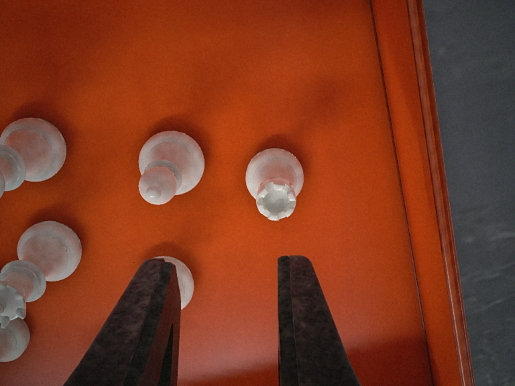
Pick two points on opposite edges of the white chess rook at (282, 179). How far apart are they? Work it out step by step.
True size ≈ 1.8 cm
Opposite edges: (251, 195), (302, 170)
Size in the image = sqrt((302 - 251)^2 + (195 - 170)^2) = 57 px
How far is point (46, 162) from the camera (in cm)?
16.9
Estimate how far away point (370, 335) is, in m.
0.20
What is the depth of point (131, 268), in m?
0.19
